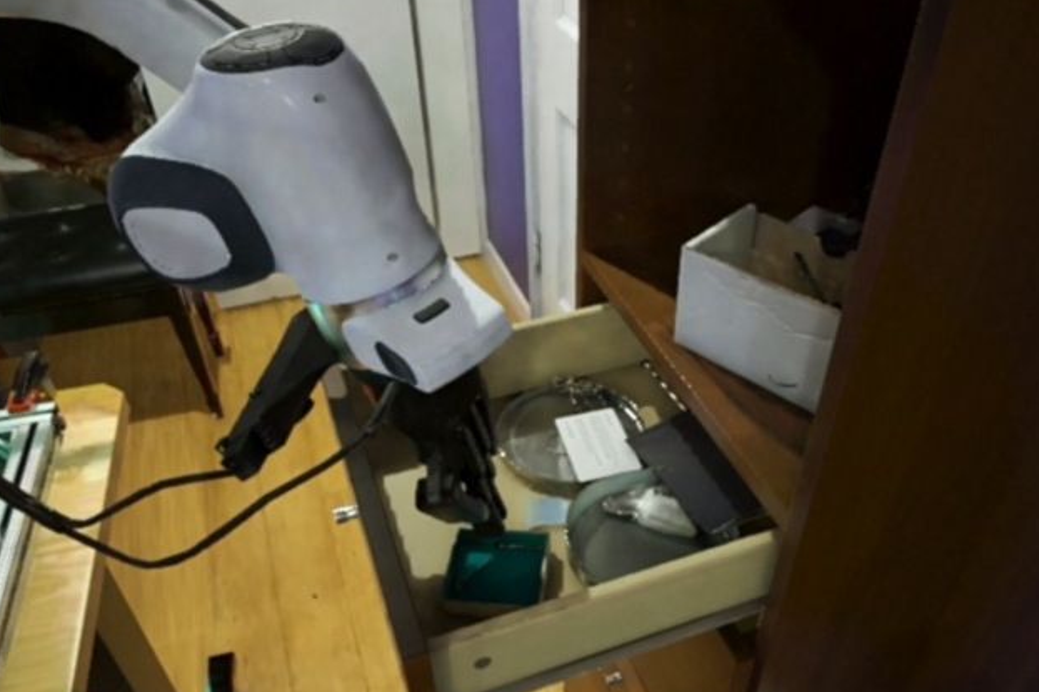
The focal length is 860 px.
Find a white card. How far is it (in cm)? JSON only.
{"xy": [601, 457], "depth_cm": 71.3}
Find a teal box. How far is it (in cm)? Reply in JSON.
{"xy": [501, 596], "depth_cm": 62.4}
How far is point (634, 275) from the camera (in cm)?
71.7
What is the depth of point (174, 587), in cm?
185.1
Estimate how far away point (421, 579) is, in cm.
63.9
